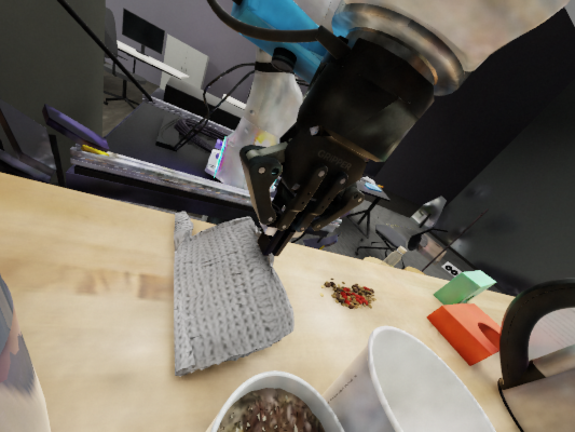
The estimated depth of the small white bowl at x=304, y=392 from the camera is 0.12 metres.
From the look of it, the orange toy block at x=468, y=338 is 0.32 metres from the camera.
The distance between the lens and the spot at pixel x=7, y=218 is 0.16 metres.
Measured in 3D, the distance from the orange toy block at x=468, y=338 to the small white bowl at x=304, y=392 is 0.33 metres.
